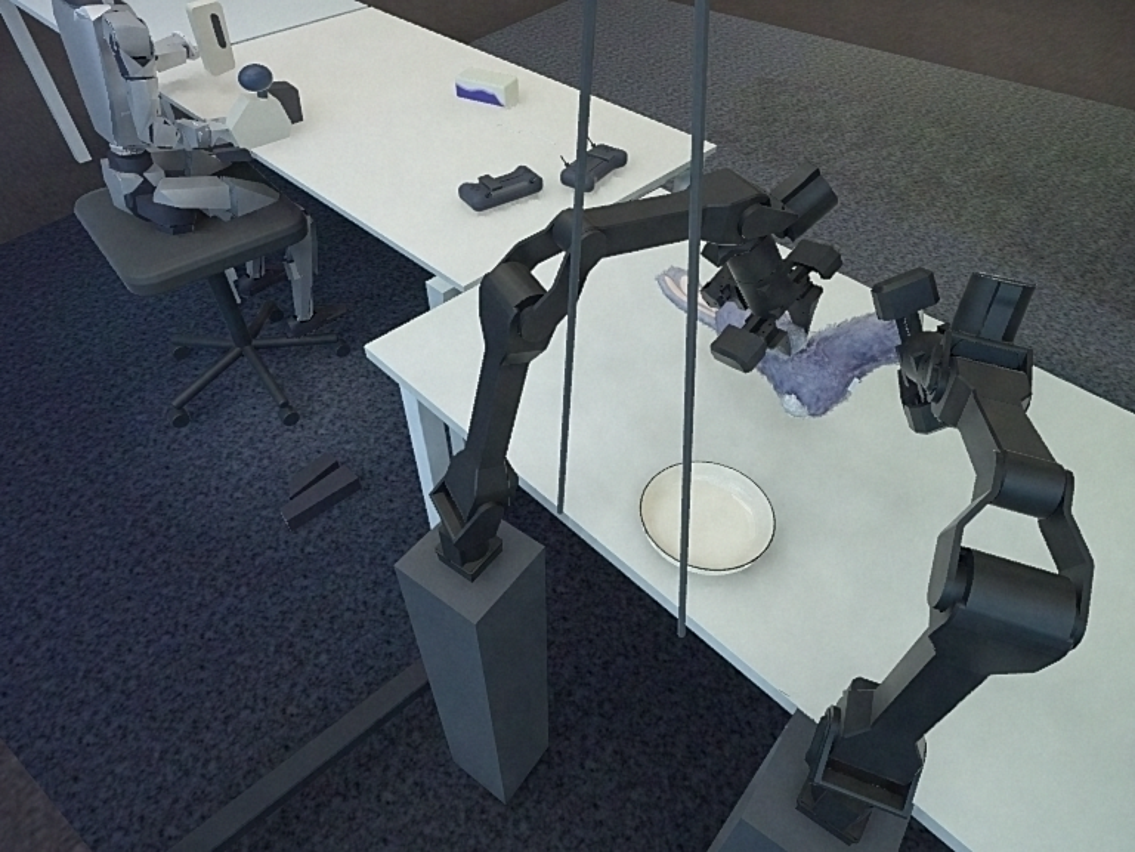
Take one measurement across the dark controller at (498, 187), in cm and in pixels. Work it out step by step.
Actual span ≈ 17.7 cm
Opposite edges: (462, 200), (539, 174)
Span in pixels = √((539 - 462)² + (200 - 174)²) = 81 px
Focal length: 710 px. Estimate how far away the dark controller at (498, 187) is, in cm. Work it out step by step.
Depth = focal length × actual span / span in pixels = 710 × 17.7 / 81 = 155.1 cm
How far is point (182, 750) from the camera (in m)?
1.480
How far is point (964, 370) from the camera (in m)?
0.627
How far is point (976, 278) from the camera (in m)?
0.675
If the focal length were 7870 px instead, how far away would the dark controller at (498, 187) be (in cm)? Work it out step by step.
Depth = focal length × actual span / span in pixels = 7870 × 17.7 / 81 = 1719.7 cm
